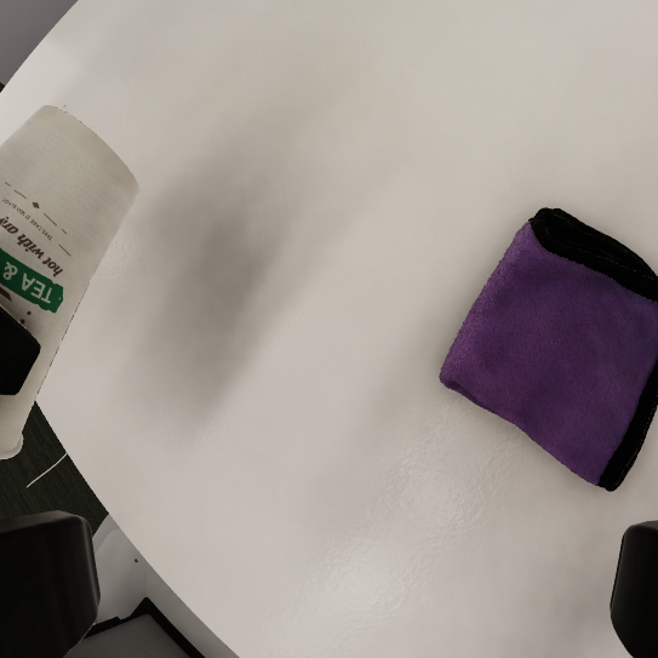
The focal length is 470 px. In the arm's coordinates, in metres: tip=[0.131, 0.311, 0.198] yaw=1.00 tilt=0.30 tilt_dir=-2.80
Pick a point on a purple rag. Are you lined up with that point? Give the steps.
Purple rag: at (535, 331)
Going straight down, the gripper lands at: (441, 477)
Error right in the picture ≈ 0.049 m
Error up in the picture ≈ 0.071 m
Picture right, in the arm's axes = (cos(yaw), sin(yaw)) = (cos(1.00), sin(1.00)) = (0.540, 0.841)
Picture up, in the arm's axes = (-sin(yaw), cos(yaw)) = (-0.841, 0.540)
Move = error right · picture right + error up · picture up = 0.049 · (0.540, 0.841) + 0.071 · (-0.841, 0.540) = (-0.033, 0.080) m
New position = tip + move = (0.131, 0.311) + (-0.033, 0.080) = (0.098, 0.391) m
Length of the move = √((-0.033)² + 0.080²) = 0.087 m
Lined up (within 0.02 m)? 0.087 ≥ 0.02, so no
